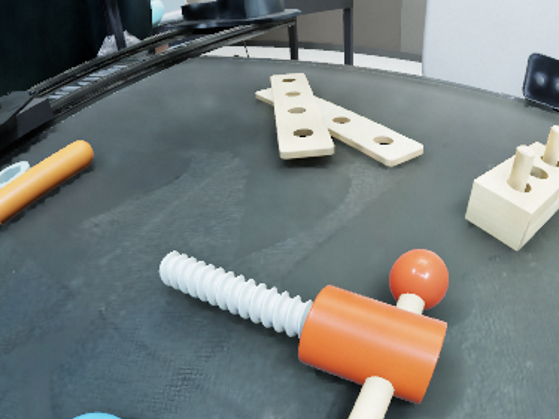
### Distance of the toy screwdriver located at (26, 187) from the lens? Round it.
20 cm

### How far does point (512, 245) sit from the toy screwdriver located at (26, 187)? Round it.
26 cm

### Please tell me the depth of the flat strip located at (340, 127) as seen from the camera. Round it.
23 cm

